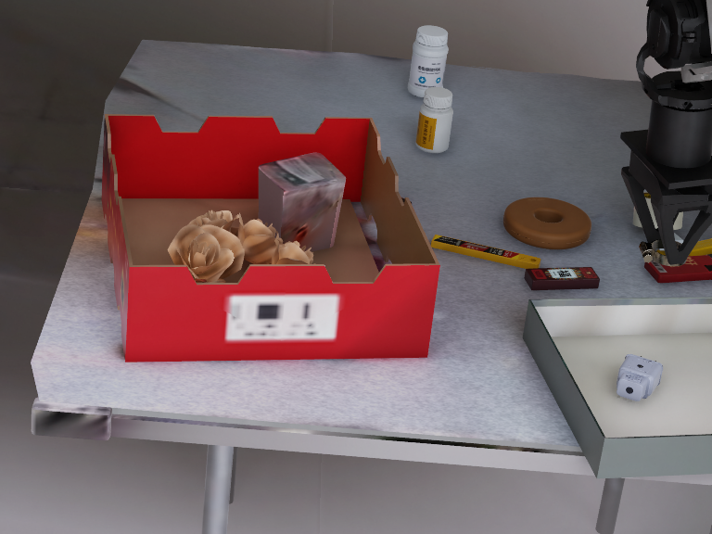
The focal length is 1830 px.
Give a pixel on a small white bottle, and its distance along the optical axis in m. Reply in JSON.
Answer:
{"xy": [427, 126], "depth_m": 1.922}

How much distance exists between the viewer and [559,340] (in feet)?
5.303

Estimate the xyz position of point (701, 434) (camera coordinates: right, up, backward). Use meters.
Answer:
(0.284, -0.138, -1.505)

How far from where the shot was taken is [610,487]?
2.258 m

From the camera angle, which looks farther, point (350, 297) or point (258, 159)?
point (258, 159)

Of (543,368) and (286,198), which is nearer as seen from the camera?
(543,368)

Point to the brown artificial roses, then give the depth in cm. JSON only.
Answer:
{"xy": [210, 251], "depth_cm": 161.4}

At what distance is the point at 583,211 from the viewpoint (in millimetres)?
1812

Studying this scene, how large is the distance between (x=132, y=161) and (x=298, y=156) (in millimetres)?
163

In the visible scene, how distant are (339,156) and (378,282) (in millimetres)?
294

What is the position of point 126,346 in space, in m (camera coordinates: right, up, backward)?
(-0.189, -0.065, -1.509)

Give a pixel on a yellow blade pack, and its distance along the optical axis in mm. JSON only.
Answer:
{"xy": [459, 247], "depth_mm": 1742}

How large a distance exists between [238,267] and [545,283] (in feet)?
0.950

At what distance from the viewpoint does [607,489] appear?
7.424 ft

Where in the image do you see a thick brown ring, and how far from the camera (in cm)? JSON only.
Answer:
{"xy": [555, 226], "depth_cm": 177.7}

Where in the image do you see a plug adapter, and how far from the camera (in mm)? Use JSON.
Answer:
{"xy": [648, 375], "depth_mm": 1535}

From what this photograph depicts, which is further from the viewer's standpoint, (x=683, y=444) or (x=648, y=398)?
(x=648, y=398)

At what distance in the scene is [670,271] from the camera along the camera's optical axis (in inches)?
68.42

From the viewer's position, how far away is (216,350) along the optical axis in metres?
1.528

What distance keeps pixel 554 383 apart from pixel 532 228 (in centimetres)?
27.2

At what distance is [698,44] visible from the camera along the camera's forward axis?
4.982ft

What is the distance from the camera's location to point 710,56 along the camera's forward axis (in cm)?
153.6
